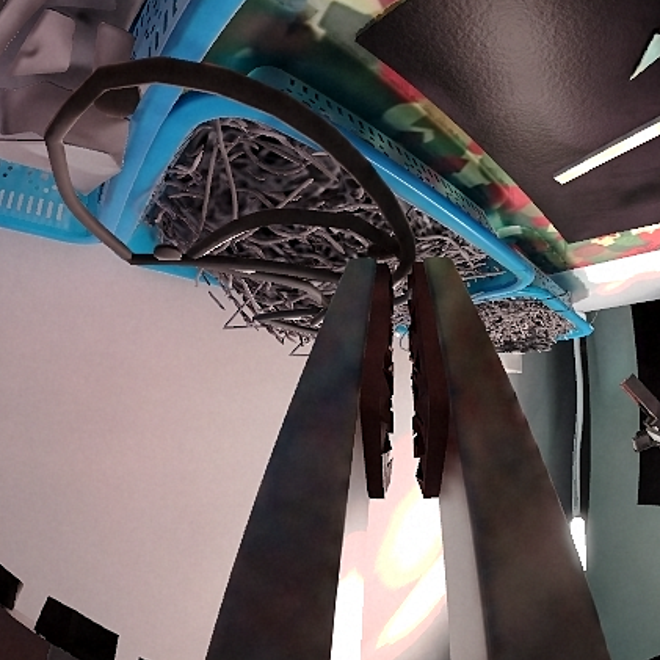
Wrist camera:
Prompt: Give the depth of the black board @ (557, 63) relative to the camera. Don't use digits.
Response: one hundred twenty-four millimetres

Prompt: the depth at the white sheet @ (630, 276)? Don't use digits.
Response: three hundred seventy-eight millimetres

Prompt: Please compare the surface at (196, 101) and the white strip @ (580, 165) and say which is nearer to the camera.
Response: the surface at (196, 101)

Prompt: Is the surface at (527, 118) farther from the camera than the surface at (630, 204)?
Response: nope

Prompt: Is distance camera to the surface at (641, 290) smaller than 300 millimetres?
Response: nope

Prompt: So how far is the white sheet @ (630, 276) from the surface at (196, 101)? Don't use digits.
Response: five hundred twenty-two millimetres

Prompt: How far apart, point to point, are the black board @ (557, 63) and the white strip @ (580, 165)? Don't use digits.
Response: ninety-one millimetres

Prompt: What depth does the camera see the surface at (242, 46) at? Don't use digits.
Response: one hundred forty-two millimetres

